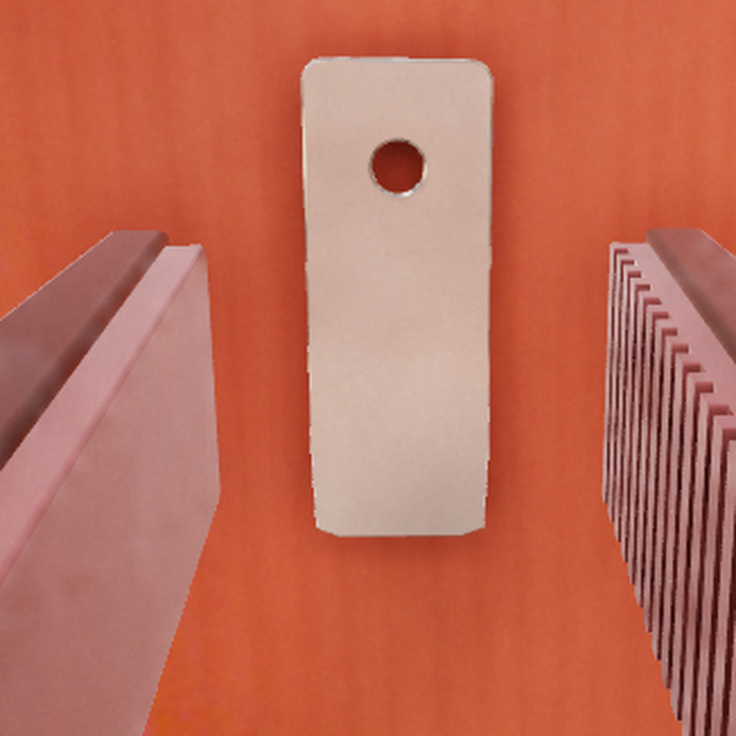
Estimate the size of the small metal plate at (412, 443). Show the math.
True span ≈ 4.8 cm
Edges: (396, 59), (396, 537)
Span in the image = 537 - 59 = 478 px
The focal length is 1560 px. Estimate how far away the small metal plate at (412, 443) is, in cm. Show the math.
Distance = focal length × true span / span in the image = 1560 × 4.8 / 478 = 15.7 cm
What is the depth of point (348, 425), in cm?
15.7
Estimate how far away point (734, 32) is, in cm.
14.8
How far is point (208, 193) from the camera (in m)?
0.151
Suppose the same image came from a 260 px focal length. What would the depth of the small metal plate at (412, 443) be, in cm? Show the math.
Distance = focal length × true span / span in the image = 260 × 4.8 / 478 = 2.6 cm
